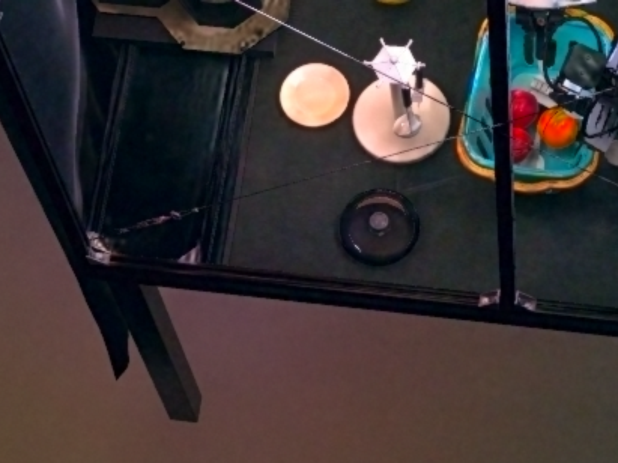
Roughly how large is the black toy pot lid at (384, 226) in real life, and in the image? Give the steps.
Real span ≈ 11.8 cm
Edge pixels: (337, 226), (421, 226)
Apparent span = 421 − 337 = 84 px
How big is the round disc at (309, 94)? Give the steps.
Real span ≈ 10.0 cm
Edge pixels: (280, 94), (348, 94)
Apparent span = 348 − 280 = 68 px
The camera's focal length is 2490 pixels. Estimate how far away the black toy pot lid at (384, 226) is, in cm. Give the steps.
Depth = focal length × real span ÷ apparent span = 2490 × 11.8 ÷ 84 = 349.8 cm
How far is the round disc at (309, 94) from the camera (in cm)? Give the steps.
Depth = focal length × real span ÷ apparent span = 2490 × 10.0 ÷ 68 = 366.2 cm
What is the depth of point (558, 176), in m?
3.383
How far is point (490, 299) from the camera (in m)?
3.447
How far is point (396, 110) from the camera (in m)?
3.526
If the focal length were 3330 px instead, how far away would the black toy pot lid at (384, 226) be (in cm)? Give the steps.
Depth = focal length × real span ÷ apparent span = 3330 × 11.8 ÷ 84 = 467.8 cm
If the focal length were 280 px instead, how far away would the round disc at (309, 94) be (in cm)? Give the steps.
Depth = focal length × real span ÷ apparent span = 280 × 10.0 ÷ 68 = 41.2 cm
